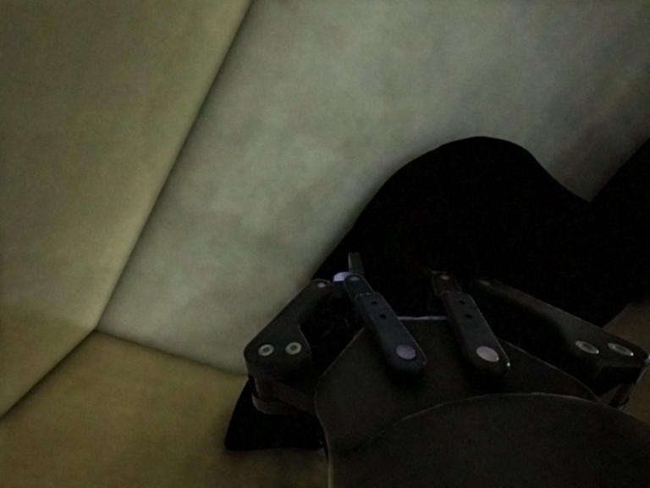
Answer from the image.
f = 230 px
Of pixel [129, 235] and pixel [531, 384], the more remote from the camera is pixel [129, 235].
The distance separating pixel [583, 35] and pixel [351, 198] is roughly 0.220 metres.
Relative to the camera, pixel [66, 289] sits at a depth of 0.133 metres.
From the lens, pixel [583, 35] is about 0.182 metres away.
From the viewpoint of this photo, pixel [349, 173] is 0.196 metres away.
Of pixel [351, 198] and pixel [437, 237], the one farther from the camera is pixel [351, 198].
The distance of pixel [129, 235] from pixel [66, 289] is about 0.050 metres.
